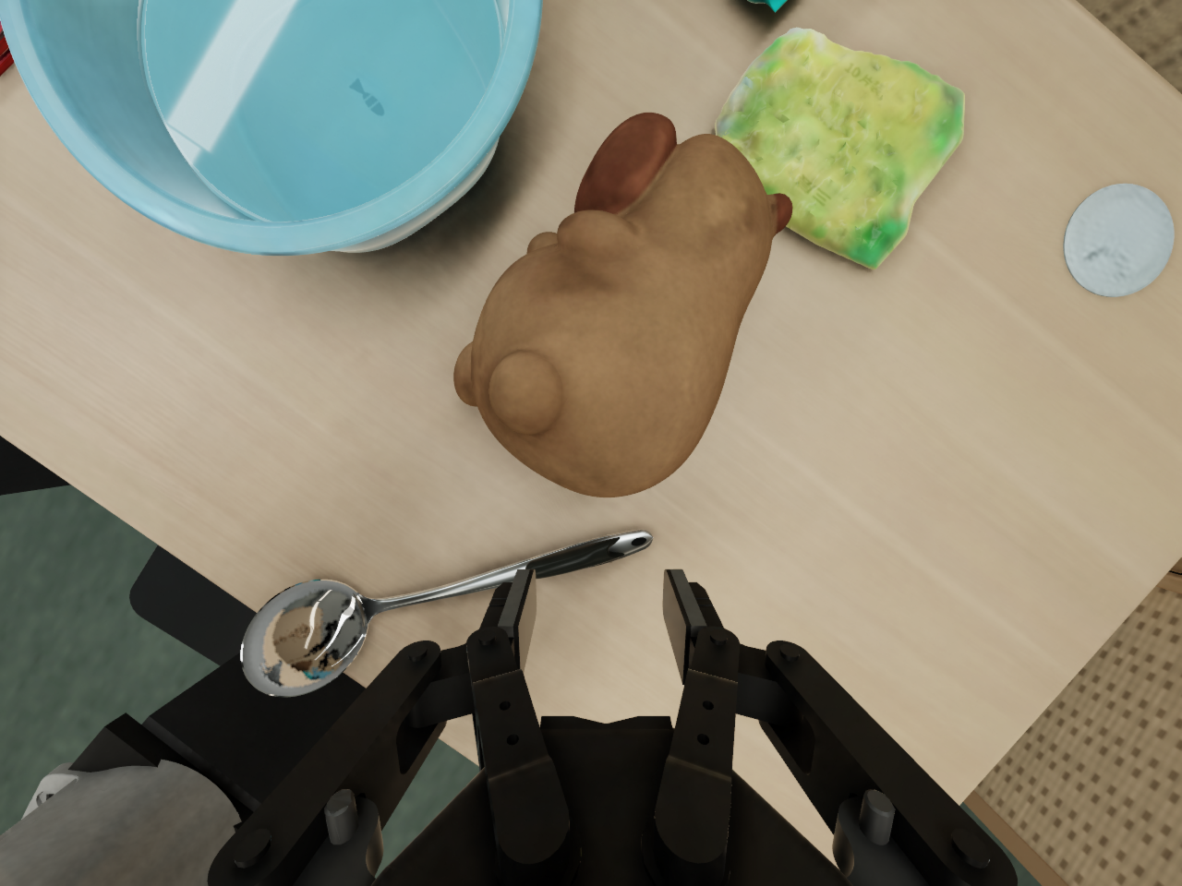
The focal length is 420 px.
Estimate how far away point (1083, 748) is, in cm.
63.3
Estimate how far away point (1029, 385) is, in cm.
30.4
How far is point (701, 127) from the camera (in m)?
0.289
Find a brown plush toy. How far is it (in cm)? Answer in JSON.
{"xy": [662, 312], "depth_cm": 18.2}
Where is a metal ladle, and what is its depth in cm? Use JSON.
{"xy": [305, 614], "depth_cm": 30.2}
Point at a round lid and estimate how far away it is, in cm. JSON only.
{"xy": [1117, 233], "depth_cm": 29.3}
